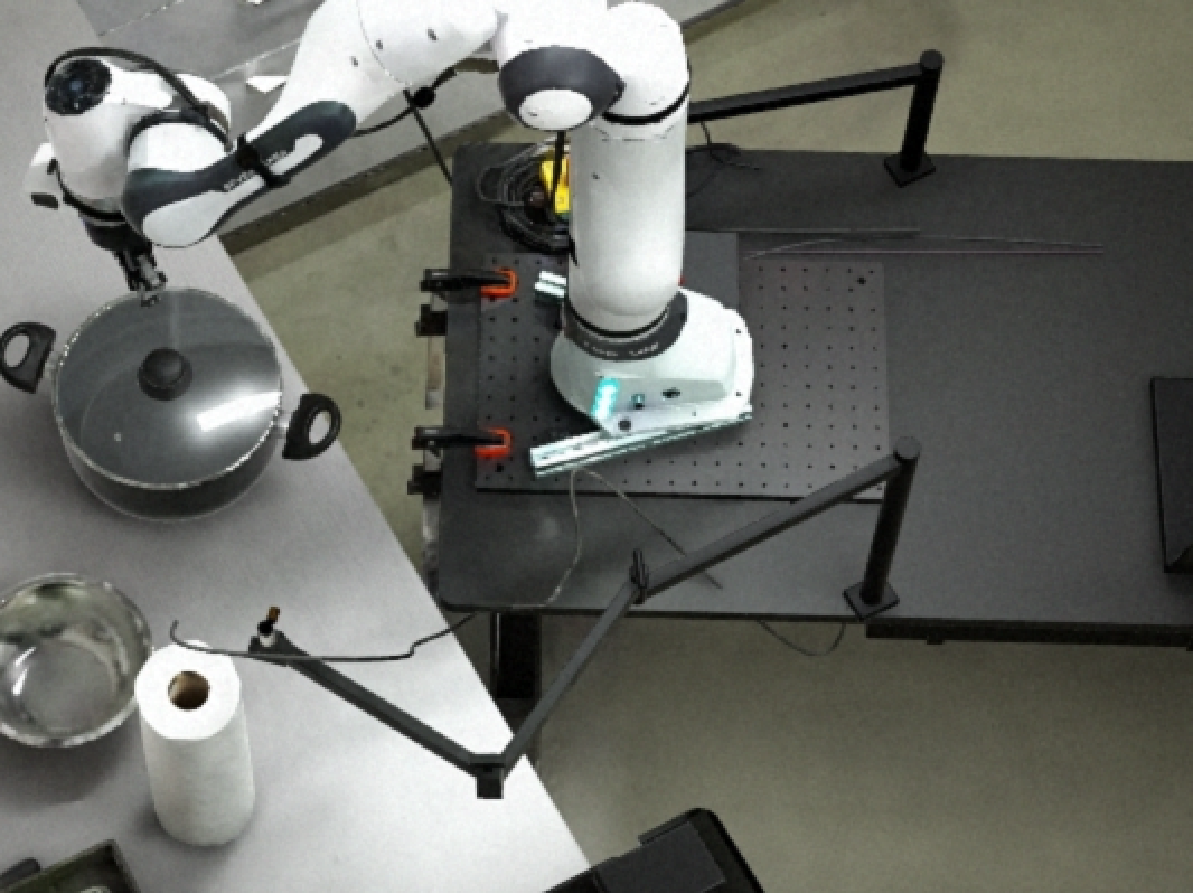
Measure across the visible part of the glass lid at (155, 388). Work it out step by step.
True span ≈ 24.7 cm
Edges: (51, 388), (282, 388)
Span in pixels = 282 - 51 = 231 px
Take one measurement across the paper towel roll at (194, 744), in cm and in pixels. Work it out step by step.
True span ≈ 10.4 cm
Edges: (143, 751), (248, 738)
Span in pixels = sqrt((248 - 143)^2 + (751 - 738)^2) = 106 px
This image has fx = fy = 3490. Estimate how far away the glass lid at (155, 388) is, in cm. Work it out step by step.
Distance = focal length * true span / span in pixels = 3490 * 24.7 / 231 = 373.2 cm
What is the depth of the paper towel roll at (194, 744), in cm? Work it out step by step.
Distance = focal length * true span / span in pixels = 3490 * 10.4 / 106 = 342.4 cm
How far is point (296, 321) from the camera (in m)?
4.964
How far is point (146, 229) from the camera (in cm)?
336.9
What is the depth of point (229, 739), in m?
3.415
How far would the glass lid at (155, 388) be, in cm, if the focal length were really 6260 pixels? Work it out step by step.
Distance = focal length * true span / span in pixels = 6260 * 24.7 / 231 = 669.4 cm
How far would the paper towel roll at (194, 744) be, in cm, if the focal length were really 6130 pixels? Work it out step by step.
Distance = focal length * true span / span in pixels = 6130 * 10.4 / 106 = 601.4 cm
